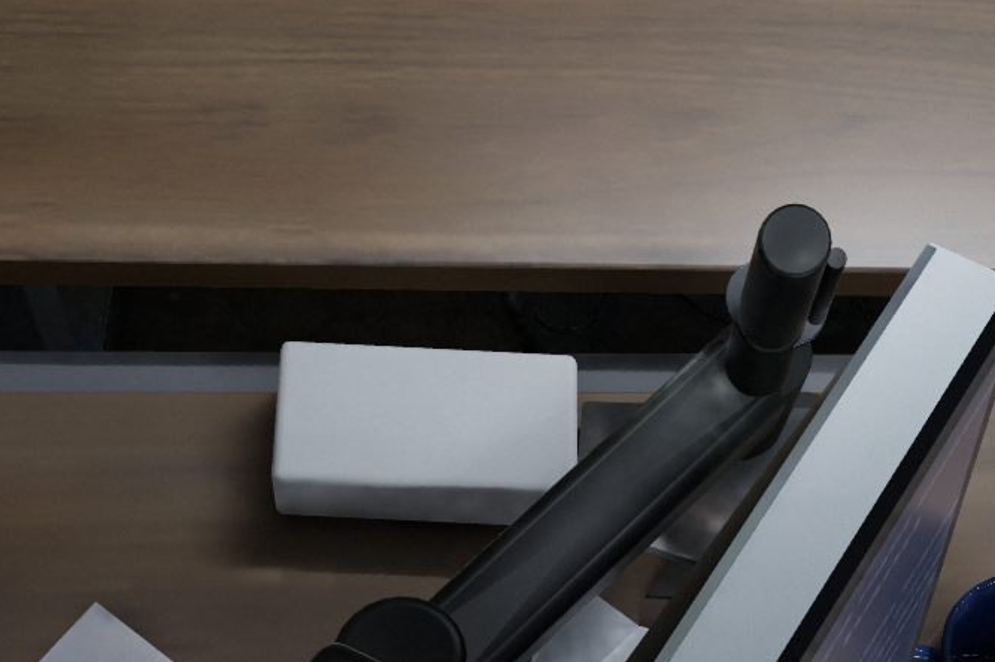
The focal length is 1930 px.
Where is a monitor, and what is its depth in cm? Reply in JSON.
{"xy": [766, 618], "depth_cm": 40.3}
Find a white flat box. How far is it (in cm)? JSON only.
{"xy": [388, 462], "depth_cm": 89.8}
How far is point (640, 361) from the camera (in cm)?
98.2
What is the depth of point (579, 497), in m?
0.833
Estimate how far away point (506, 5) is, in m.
1.009
